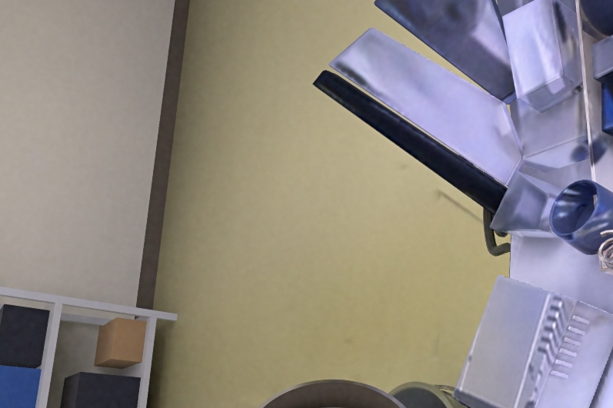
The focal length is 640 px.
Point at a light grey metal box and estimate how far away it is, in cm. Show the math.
Location: (527, 360)
Edges: (471, 344), (595, 391)
Span in the image = √((595 - 471)² + (391 - 344)²) = 133 px
Physical span ≈ 6.6 cm
Distance = focal length · physical span / span in the image = 640 · 6.6 / 133 = 31.8 cm
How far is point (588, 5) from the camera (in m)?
0.32
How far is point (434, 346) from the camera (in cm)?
157.5
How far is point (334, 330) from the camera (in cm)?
197.4
